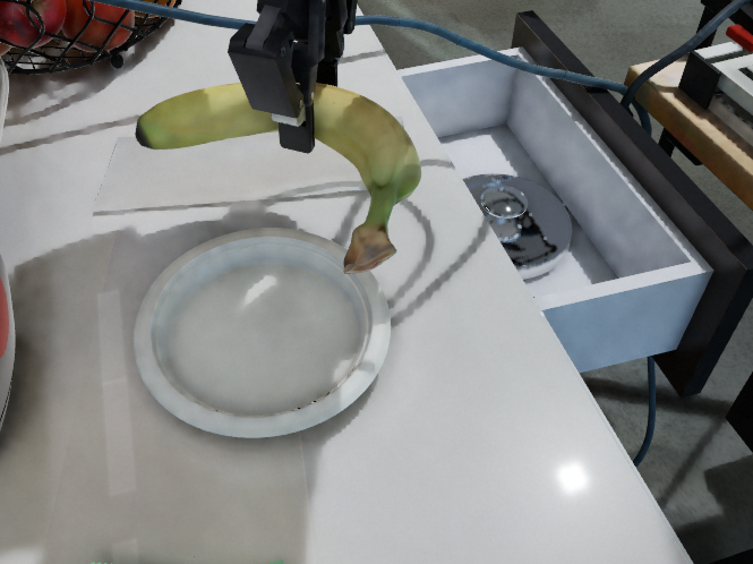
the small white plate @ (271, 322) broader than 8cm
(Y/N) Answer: Y
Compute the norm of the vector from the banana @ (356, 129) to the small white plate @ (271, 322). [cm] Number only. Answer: 12.8
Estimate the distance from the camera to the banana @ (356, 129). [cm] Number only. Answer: 44.5
